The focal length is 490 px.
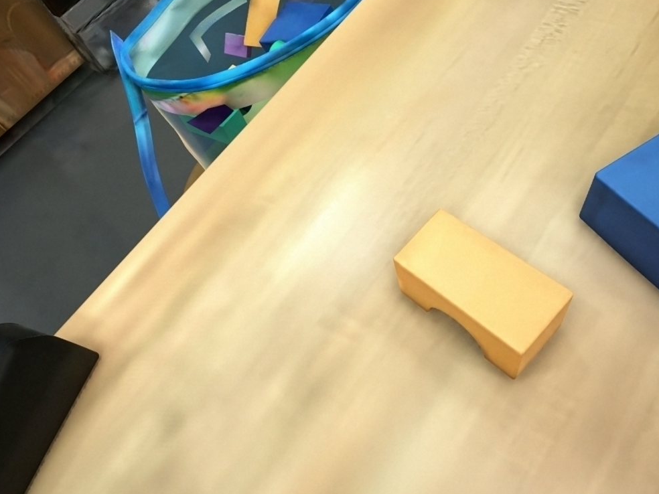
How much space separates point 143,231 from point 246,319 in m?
1.54

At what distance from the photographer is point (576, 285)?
256 mm

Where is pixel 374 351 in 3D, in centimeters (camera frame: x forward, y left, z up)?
(26.4, -2.4, -5.6)

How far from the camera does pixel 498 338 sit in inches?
8.41

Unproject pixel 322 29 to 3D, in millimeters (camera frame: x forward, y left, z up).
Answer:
(490, 7, 218)

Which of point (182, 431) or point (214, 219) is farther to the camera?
point (214, 219)

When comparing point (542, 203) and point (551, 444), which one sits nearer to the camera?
point (551, 444)

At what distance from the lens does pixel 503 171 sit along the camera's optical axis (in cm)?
30.1

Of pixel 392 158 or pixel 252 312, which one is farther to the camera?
pixel 392 158

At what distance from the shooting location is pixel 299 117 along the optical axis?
0.37 meters

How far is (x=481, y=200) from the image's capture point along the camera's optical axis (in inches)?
11.59

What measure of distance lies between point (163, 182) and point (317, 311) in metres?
1.66

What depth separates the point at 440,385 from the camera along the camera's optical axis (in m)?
0.25

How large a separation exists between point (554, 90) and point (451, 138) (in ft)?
0.24

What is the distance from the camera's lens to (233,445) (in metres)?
0.26

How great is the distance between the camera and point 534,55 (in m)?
0.34

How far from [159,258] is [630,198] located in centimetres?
27.8

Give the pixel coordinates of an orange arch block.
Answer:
(471, 274)
